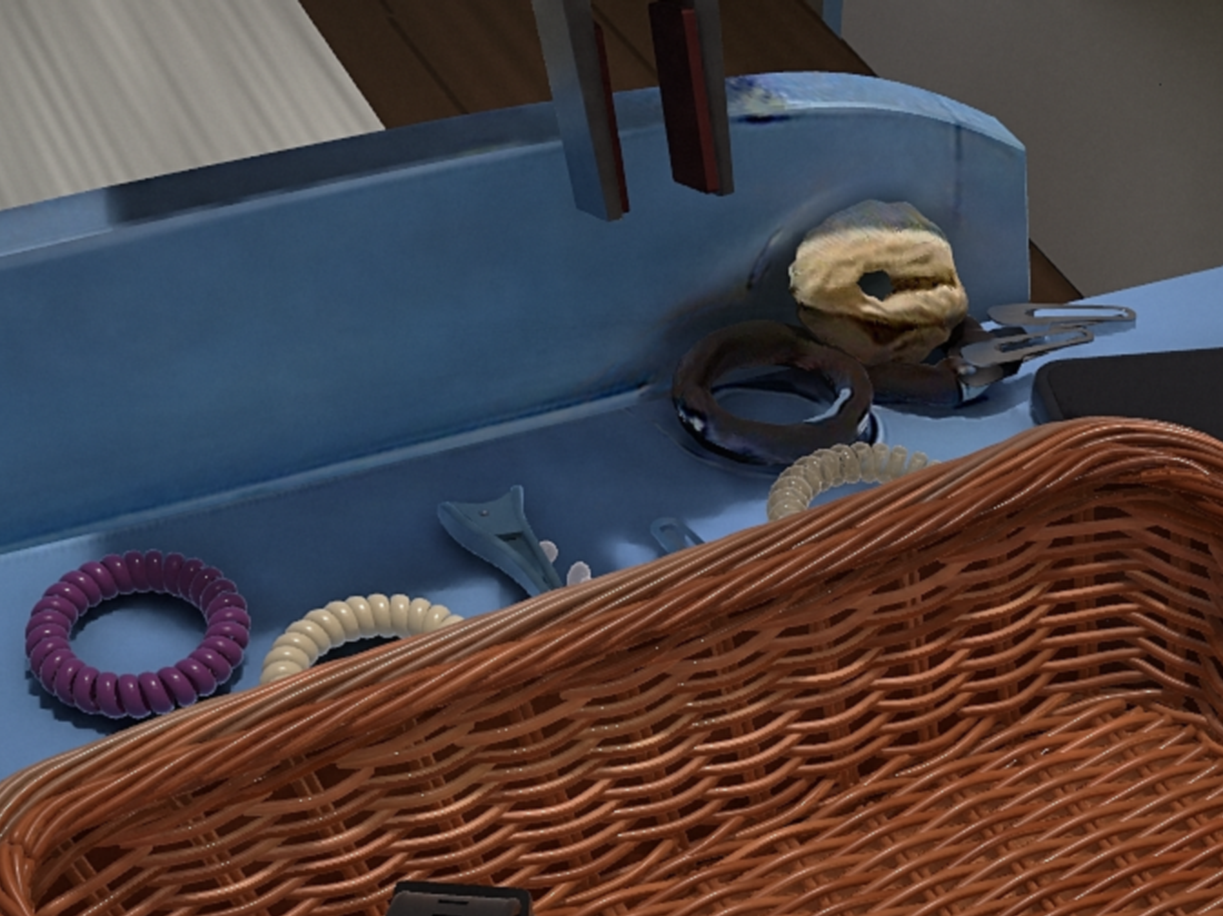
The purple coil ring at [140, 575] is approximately 5.2 cm in width.
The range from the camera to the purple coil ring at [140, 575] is 60.7 cm.
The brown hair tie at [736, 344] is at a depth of 67.9 cm.
